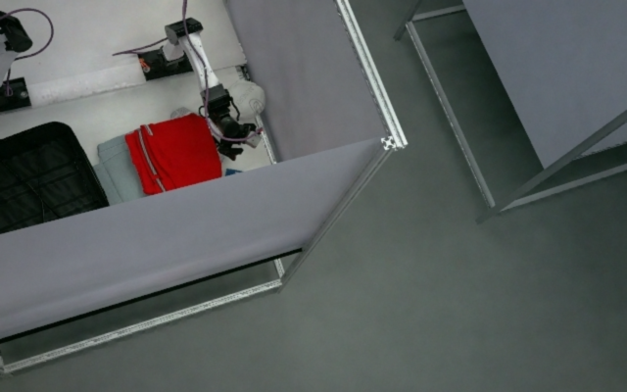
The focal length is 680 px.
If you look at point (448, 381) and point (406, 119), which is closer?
point (448, 381)

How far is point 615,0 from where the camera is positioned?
227.8cm

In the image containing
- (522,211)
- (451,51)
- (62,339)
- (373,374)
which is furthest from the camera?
(451,51)

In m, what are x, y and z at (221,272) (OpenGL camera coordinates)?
(-0.330, -0.277, -2.469)

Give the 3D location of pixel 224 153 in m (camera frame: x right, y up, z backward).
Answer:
(-0.305, 0.147, -2.358)

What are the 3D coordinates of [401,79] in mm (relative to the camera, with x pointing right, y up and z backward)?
(478, 633, -3732)

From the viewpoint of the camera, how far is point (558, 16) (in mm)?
2547

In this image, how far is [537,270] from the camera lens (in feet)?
11.51

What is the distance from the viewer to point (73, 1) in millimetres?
2619

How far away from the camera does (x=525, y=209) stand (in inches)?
142.35

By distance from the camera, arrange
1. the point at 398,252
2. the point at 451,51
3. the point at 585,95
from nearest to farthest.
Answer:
the point at 585,95 → the point at 398,252 → the point at 451,51

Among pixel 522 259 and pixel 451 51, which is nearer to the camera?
pixel 522 259

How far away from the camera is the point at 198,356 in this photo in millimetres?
3030

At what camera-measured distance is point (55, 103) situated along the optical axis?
2.47 m

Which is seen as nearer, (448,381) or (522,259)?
(448,381)

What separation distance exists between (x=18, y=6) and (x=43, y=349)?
1406 mm

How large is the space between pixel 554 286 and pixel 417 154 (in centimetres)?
97.1

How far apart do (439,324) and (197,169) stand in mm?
1518

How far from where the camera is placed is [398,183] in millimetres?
3516

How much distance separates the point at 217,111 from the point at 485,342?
6.141ft

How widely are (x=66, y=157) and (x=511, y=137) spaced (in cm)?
238.1

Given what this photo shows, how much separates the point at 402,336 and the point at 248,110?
1.39 meters

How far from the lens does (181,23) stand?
2216mm
